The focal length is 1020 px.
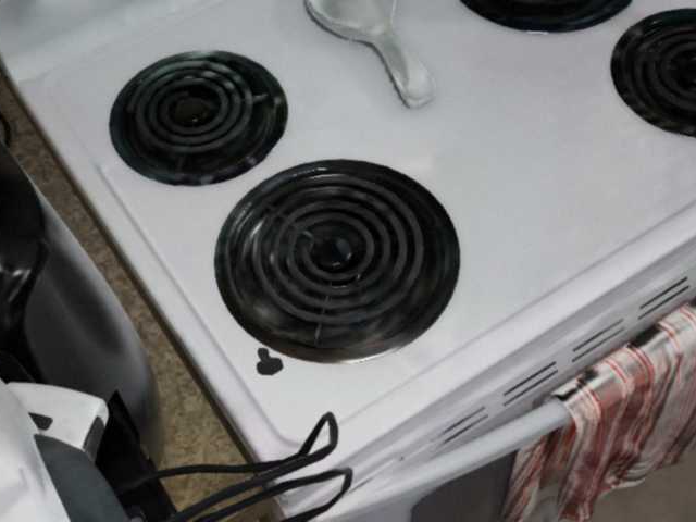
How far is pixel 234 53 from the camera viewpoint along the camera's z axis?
3.669 feet

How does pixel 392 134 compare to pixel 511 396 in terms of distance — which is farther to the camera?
pixel 392 134

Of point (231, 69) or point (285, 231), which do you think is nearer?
point (285, 231)

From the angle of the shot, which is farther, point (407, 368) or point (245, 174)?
point (245, 174)

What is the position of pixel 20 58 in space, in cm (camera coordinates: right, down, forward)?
(-35.6, -22.0, 109.9)

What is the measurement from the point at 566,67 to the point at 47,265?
65.2 cm

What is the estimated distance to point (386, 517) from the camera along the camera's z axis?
3.425ft

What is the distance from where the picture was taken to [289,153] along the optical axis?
3.422 feet

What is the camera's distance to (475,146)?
1043 mm

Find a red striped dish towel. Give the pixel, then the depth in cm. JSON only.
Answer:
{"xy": [614, 435], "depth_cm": 102.4}

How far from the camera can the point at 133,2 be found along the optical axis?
44.74 inches

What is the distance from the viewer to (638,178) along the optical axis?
39.86 inches

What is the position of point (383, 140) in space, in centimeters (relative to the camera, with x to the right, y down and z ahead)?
(3.6, -12.4, 105.0)

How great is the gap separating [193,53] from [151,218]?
0.725 feet

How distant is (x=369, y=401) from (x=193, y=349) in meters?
0.165

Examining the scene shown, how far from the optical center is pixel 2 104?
3.756 feet

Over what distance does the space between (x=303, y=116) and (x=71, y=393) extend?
0.529 m

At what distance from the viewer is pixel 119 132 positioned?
105.7 cm
